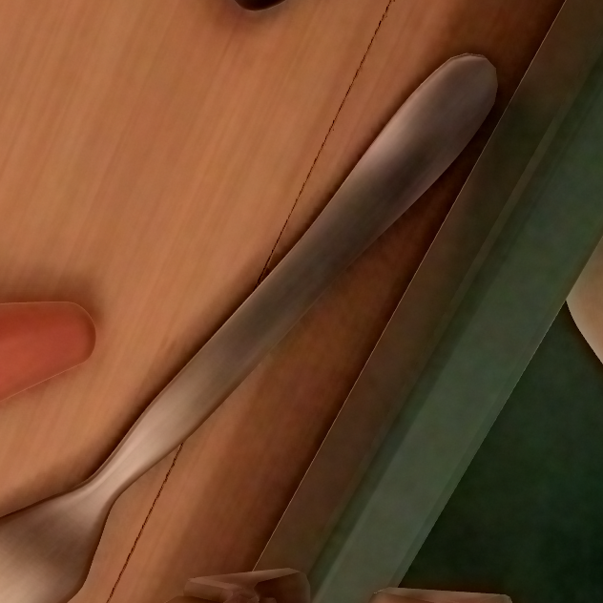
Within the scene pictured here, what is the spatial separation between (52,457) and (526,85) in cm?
13.2

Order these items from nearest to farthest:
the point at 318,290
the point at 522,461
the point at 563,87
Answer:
1. the point at 563,87
2. the point at 318,290
3. the point at 522,461

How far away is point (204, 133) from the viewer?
233 millimetres

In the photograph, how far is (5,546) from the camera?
24.6cm

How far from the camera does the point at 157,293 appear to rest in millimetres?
241

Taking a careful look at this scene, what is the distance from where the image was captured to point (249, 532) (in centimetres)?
26.1

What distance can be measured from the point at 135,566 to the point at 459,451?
0.109 m

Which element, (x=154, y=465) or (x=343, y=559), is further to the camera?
(x=154, y=465)

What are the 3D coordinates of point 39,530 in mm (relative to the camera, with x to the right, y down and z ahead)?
(-59, 51, 245)

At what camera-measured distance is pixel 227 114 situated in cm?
23.2

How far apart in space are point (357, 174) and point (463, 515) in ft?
0.296

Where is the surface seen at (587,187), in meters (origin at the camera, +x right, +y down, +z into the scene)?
(0.045, -0.018, 0.171)

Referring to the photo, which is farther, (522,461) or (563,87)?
(522,461)

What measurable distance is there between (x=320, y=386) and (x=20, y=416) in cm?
6.7

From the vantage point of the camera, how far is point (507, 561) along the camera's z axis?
0.887ft

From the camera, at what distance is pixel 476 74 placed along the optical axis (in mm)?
235

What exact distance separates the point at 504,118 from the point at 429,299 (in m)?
0.042

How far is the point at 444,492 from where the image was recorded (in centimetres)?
18.2

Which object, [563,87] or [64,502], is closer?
[563,87]

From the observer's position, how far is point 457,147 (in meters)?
0.237

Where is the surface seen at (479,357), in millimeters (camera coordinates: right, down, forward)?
(29, 9, 176)

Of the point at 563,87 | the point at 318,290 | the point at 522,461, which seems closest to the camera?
the point at 563,87

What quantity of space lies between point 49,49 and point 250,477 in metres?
0.105
